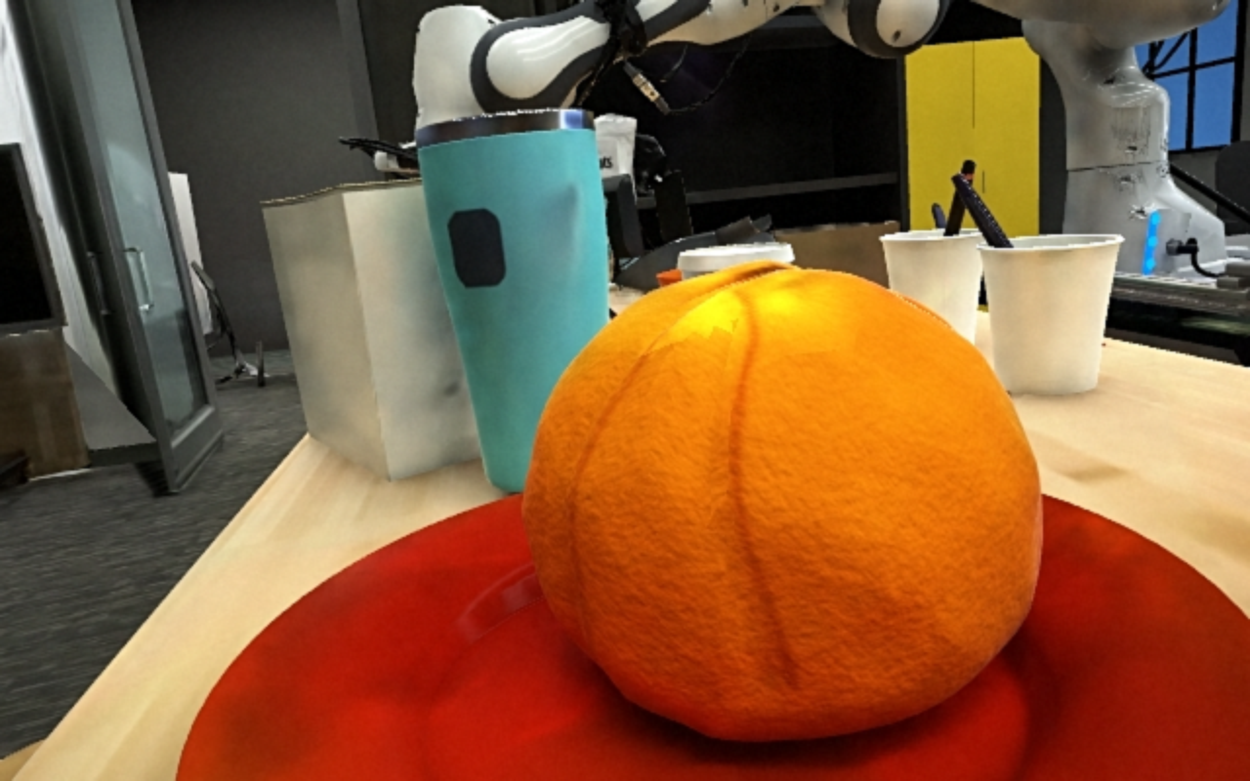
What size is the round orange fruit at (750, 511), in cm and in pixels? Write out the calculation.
Physical size ≈ 12.9 cm
Edge pixels: (535, 570), (1027, 436)
Size in the image = sqrt((1027 - 535)^2 + (570 - 436)^2) = 510 px
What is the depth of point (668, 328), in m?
0.212
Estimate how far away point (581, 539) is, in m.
0.205
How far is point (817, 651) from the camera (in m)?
0.187
